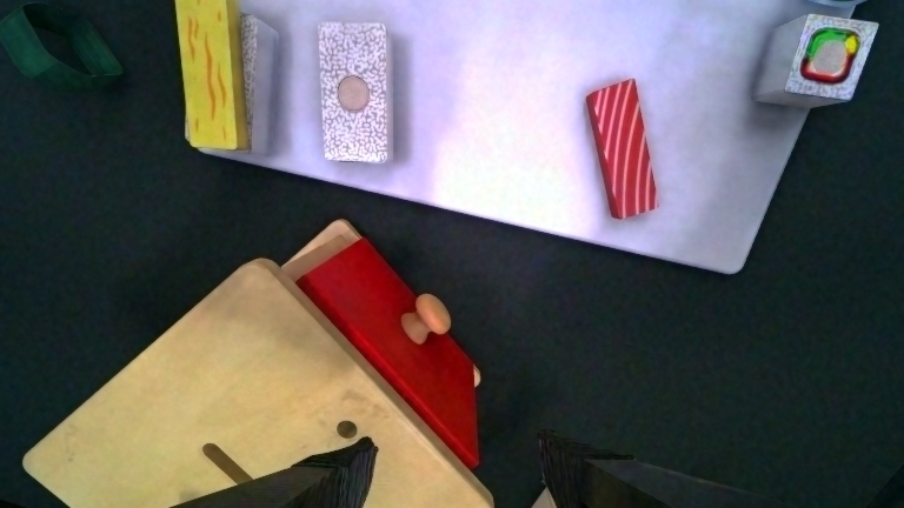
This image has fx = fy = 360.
lateral and vertical fingertip move to the salmon slice at pixel (630, 162): right 102 millimetres and up 102 millimetres
Wrist image vertical direction from the gripper axis for the rice block at pixel (263, 38): up
jaw tips to the white block at pixel (363, 84) forward along the approach axis: 95 millimetres
horizontal and vertical fingertip correction for the seaweed band at pixel (107, 69): left 211 millimetres and up 160 millimetres
the rice block at pixel (263, 38) L-R distance from jaws: left 103 millimetres
the white sushi slice at pixel (801, 49) side relative to gripper (left/right): right
end effector tip to pixel (431, 394) distance: 56 millimetres
the white block at pixel (363, 84) horizontal side vs hand: left
